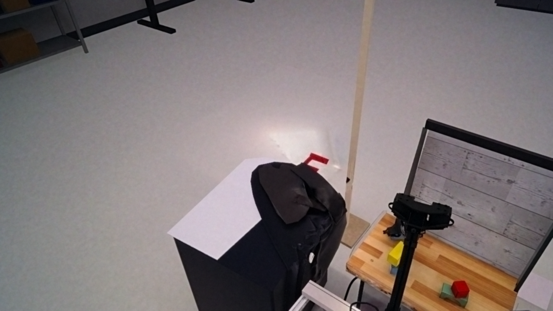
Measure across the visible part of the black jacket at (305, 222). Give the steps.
Actual size ~ 44.0 cm
Edges: (289, 162), (321, 279)
Apparent size = sqrt((321 - 289)**2 + (279 - 162)**2) = 121 px
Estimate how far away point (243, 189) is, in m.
1.360
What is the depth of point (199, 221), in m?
1.249
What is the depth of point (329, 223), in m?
1.164
